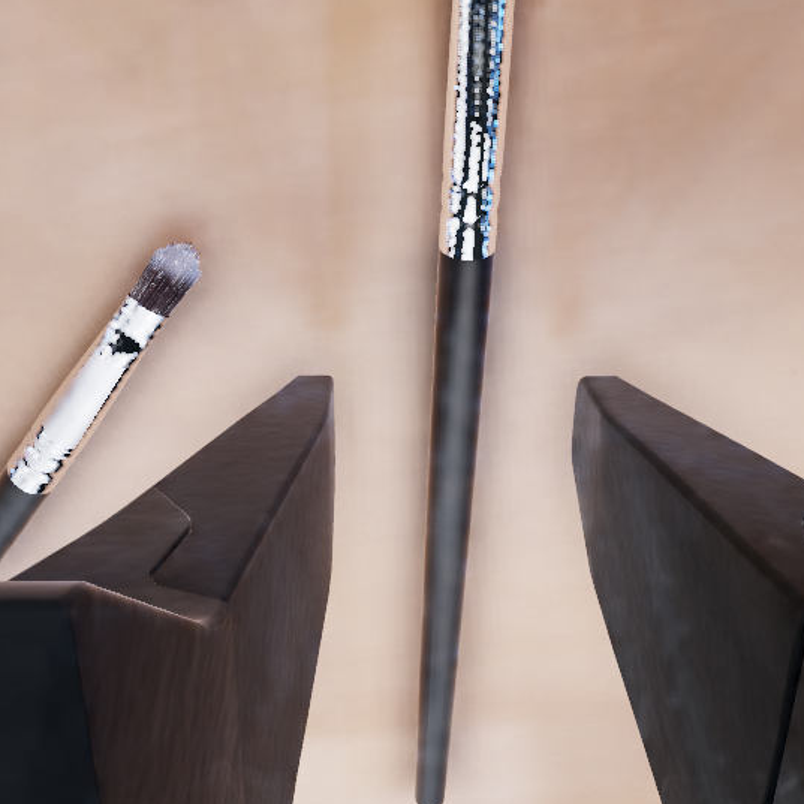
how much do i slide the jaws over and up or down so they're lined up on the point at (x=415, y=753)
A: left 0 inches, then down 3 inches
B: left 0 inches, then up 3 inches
A
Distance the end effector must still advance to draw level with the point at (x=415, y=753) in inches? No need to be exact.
1 inch.
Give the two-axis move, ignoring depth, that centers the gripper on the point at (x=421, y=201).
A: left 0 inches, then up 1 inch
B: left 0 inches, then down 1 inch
A
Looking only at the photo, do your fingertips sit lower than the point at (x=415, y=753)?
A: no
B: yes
A
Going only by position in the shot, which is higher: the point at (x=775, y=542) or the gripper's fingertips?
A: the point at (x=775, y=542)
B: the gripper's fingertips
B
